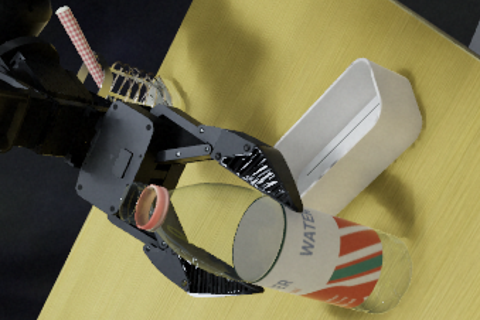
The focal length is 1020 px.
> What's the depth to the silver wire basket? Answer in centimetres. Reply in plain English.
The distance between the lens and the silver wire basket is 117.7cm.
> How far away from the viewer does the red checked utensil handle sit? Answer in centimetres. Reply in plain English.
The picture puts the red checked utensil handle at a depth of 109.1cm.
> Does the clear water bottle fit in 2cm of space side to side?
Nope.
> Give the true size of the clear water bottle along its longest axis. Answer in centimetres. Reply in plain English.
The maximum extent of the clear water bottle is roughly 22.4cm.
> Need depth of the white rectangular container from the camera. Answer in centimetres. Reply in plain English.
As far as I can tell, the white rectangular container is 90.7cm from the camera.
